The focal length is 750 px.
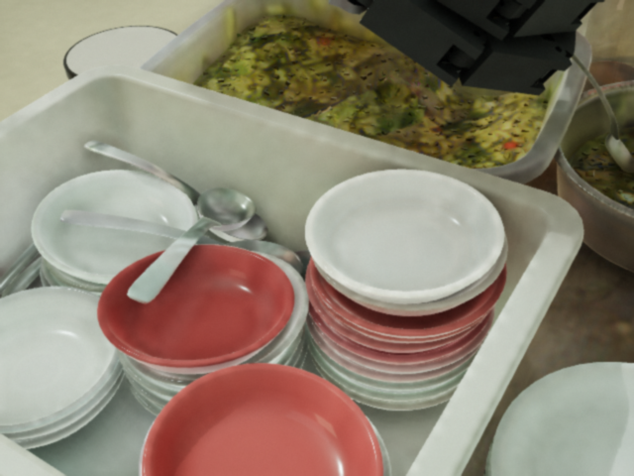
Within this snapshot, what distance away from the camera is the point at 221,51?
59.6 centimetres

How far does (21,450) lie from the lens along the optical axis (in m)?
0.273

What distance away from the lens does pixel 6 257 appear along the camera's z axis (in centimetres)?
45.5

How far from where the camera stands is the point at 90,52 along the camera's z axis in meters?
1.373

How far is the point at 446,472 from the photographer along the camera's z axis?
25.9 centimetres

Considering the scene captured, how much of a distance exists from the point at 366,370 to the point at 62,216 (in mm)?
197

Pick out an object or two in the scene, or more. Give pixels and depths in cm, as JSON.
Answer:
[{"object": "white sauce dish", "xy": [375, 213], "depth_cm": 38.8}, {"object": "metal spoon", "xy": [625, 159], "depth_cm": 46.7}, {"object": "steel soup spoon", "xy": [216, 200], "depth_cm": 46.7}]

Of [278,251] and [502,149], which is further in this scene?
[502,149]

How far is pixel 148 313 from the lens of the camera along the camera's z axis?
14.76 inches

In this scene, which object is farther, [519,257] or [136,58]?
[136,58]

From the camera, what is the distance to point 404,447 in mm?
365

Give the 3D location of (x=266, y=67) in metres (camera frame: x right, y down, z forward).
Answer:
(-0.039, -0.133, 0.586)

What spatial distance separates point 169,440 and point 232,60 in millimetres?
360

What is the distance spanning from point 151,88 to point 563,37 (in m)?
0.249

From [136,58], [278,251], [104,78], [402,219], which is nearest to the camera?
[402,219]

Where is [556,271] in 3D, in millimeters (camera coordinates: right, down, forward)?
(106, 15, 332)

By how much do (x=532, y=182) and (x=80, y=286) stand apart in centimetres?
31.2

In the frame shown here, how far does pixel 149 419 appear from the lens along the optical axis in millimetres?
384
